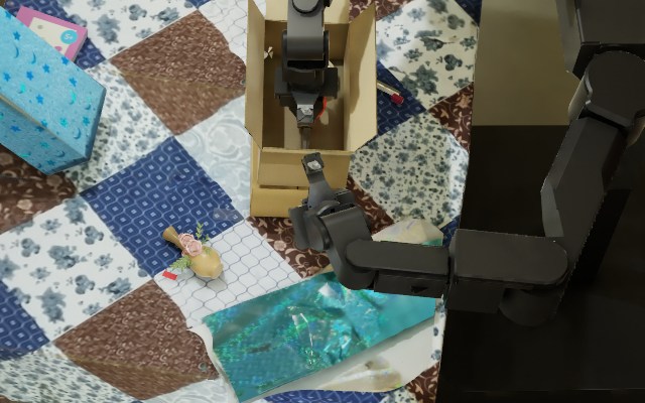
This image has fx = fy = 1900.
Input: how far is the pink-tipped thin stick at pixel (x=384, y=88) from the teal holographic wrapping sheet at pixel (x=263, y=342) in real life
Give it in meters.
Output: 0.55
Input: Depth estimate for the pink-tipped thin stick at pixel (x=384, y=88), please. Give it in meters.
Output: 3.34
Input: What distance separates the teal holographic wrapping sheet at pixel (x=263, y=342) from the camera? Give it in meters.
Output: 3.06
